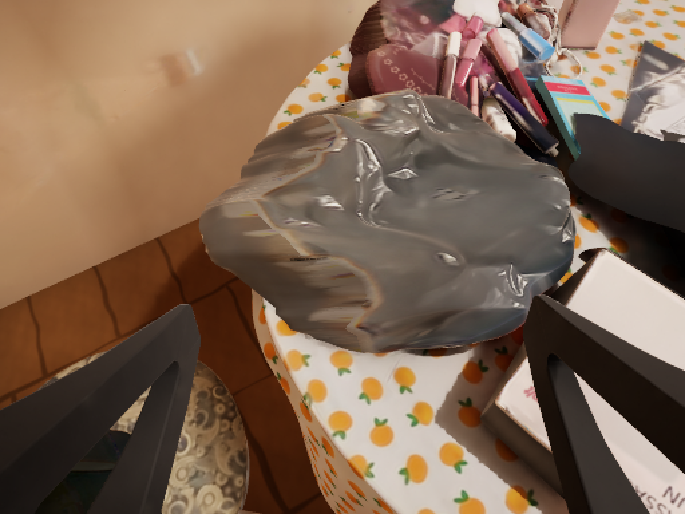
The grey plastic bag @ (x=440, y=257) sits 314 mm from the camera.
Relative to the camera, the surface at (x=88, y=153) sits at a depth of 1089 mm.
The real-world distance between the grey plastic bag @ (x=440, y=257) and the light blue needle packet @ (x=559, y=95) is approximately 315 mm.
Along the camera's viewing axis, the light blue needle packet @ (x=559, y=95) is 498 mm out.
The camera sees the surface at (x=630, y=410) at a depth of 74 mm.
